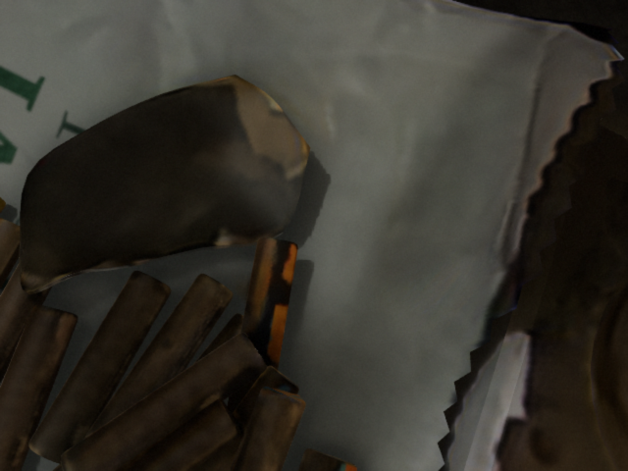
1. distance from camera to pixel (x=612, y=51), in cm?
18.3 centimeters
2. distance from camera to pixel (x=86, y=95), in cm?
22.4 centimeters
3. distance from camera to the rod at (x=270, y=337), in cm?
19.9 centimeters
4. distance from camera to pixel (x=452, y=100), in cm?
21.6 centimeters
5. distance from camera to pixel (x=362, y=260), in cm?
21.4 centimeters
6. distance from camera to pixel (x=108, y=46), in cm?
22.8 centimeters
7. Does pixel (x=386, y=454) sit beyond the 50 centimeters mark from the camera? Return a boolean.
false
